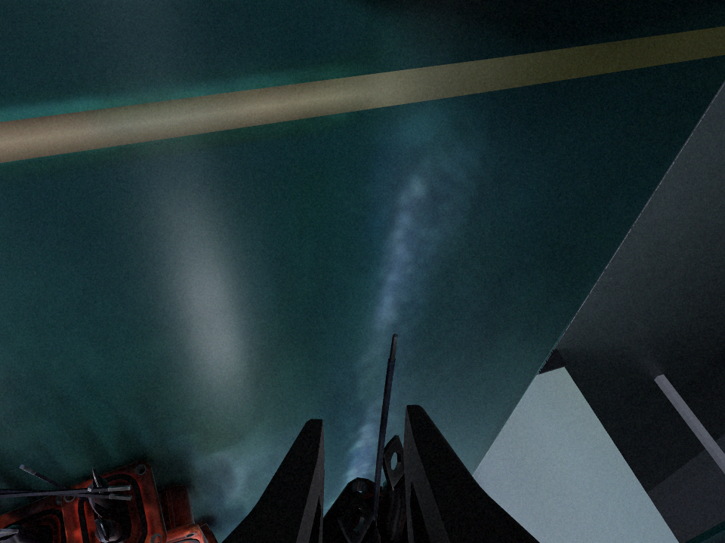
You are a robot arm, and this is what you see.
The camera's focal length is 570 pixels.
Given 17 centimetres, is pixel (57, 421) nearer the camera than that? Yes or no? No
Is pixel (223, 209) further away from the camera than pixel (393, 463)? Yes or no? No
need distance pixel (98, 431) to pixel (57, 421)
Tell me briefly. Straight line: 1.9 centimetres.
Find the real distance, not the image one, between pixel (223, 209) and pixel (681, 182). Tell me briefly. Roughly 181.0 centimetres.
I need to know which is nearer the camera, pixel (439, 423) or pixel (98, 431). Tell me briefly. pixel (98, 431)
